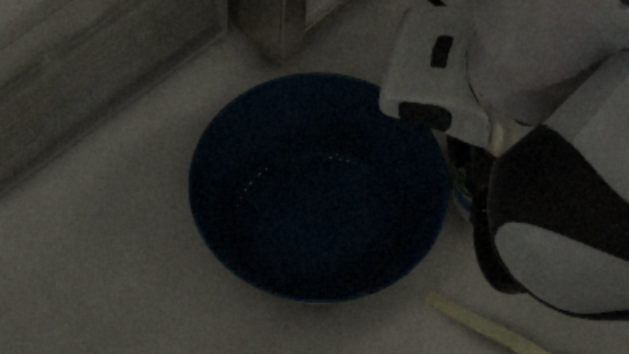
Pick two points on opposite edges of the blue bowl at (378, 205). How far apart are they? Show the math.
Actual size ≈ 17.3 cm
Opposite edges: (221, 109), (412, 268)
Apparent size = sqrt((412 - 221)^2 + (268 - 109)^2) = 249 px
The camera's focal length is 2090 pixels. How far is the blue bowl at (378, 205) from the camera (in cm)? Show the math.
Distance from the camera = focal length * actual size / apparent size = 2090 * 17.3 / 249 = 145.2 cm
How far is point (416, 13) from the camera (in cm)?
116.0
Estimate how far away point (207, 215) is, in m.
1.418
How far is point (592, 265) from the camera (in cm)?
97.3
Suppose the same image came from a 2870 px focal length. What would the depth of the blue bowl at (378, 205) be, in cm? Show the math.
Distance from the camera = focal length * actual size / apparent size = 2870 * 17.3 / 249 = 199.4 cm
